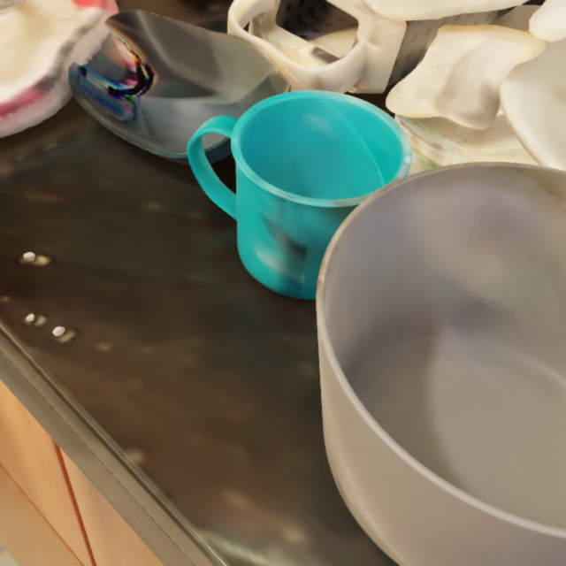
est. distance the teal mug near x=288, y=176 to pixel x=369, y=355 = 4.2 inches
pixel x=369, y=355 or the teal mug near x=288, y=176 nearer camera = Pixel x=369, y=355
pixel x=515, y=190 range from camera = 11.2 inches
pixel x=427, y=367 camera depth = 12.7 inches
